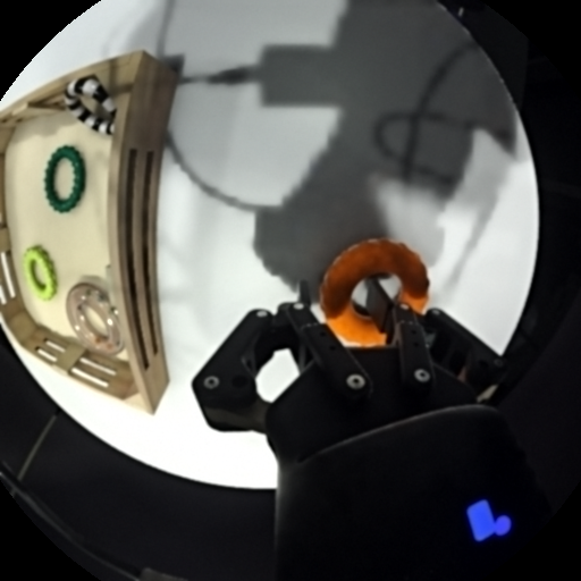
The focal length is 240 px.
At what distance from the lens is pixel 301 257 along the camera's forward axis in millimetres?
173

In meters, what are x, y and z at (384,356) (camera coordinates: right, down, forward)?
(0.039, 0.027, 0.091)

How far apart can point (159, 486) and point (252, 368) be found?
125.3 cm

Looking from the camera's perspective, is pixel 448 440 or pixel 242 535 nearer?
pixel 448 440

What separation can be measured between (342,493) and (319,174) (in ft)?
0.533

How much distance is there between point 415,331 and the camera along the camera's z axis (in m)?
0.095

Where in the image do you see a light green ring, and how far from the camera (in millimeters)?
[43, 260], 155 millimeters

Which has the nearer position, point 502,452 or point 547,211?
point 502,452

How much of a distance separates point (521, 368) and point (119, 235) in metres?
1.404

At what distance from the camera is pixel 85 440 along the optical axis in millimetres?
720

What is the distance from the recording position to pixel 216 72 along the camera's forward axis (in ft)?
0.361

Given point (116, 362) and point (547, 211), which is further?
point (547, 211)

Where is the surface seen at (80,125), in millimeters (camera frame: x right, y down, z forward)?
(-180, -141, 111)

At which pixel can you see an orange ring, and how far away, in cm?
[331, 302], 16.4 cm

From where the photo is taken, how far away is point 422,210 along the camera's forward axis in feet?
0.508

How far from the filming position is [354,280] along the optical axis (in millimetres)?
156

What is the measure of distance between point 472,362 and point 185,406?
1.003 feet

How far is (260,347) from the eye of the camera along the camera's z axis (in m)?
0.119

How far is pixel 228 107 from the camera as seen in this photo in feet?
0.406

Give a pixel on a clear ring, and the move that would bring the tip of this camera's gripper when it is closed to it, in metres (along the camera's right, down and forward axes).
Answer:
(107, 316), offset (-0.198, 0.023, 0.000)

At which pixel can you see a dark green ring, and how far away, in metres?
(49, 187), 0.124 metres
